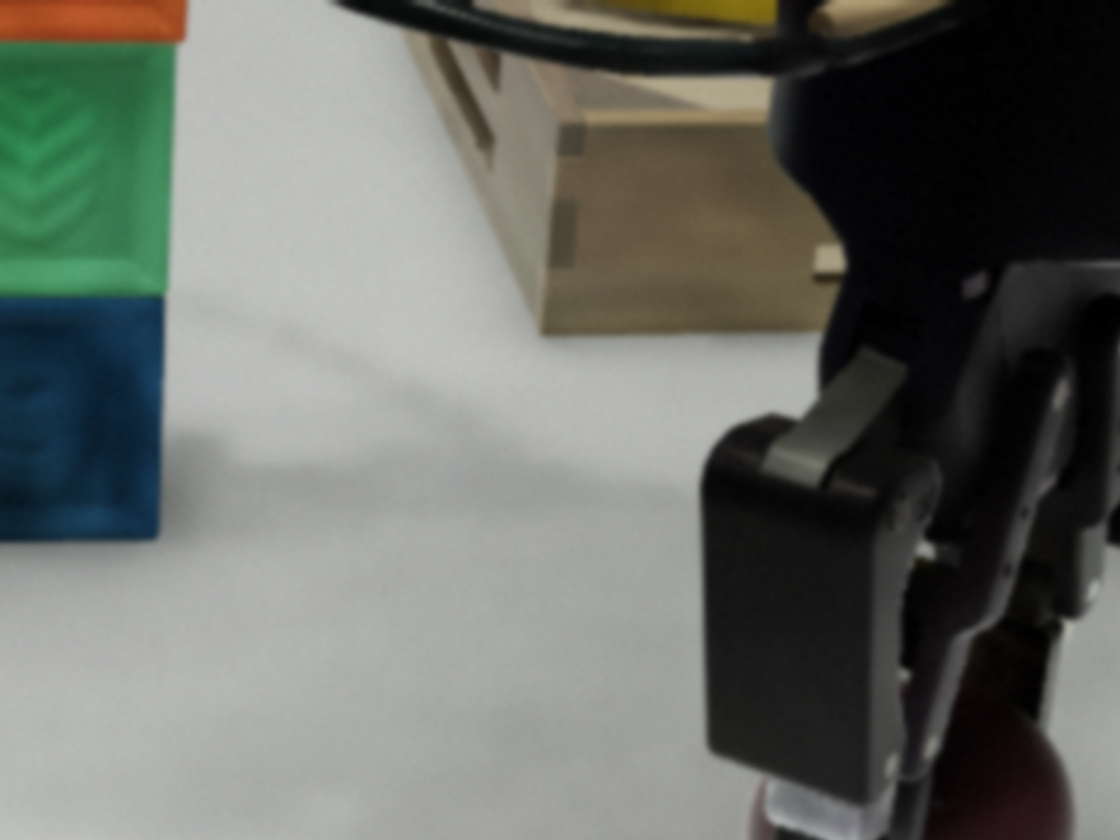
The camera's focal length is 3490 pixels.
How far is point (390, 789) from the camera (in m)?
0.633
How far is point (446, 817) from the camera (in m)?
0.626
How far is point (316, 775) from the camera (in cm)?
63.6
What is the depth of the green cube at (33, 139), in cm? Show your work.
True size ≈ 5.1 cm
Edges: (33, 42), (33, 297)
Size in the image = 297 - 42 = 255 px
Distance from the camera = focal length × true size / size in the image = 3490 × 5.1 / 255 = 69.8 cm
